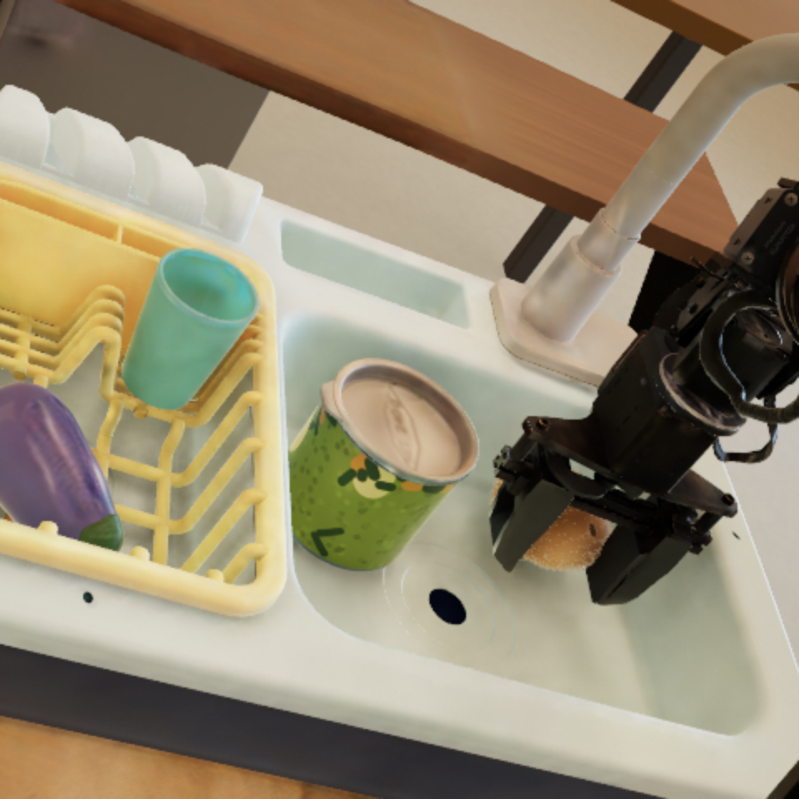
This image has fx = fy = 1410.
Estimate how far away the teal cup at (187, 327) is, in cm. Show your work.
Actual size ≈ 6.2 cm
Edges: (149, 404), (222, 258)
Apparent size = √((222 − 149)² + (404 − 258)²) = 163 px
Depth = focal length × actual size / apparent size = 1410 × 6.2 / 163 = 53.6 cm
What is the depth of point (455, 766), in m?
0.50
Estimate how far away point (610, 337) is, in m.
0.67
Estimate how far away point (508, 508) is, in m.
0.59
